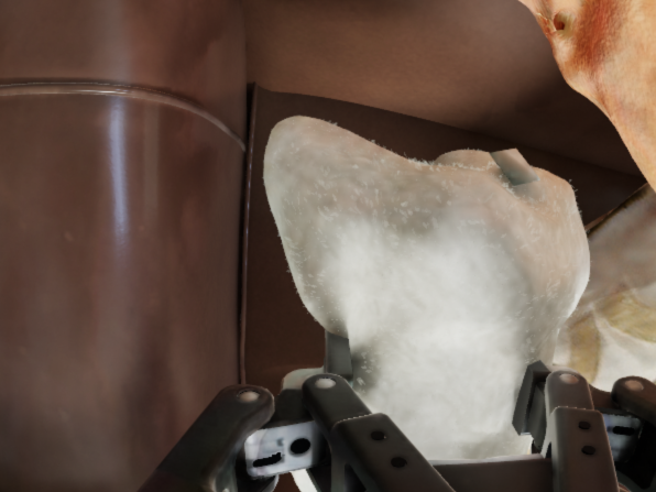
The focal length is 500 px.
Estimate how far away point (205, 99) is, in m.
0.22
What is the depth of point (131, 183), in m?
0.19
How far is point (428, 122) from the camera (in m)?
0.37
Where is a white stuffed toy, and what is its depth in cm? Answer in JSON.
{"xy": [480, 288], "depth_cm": 12.4}
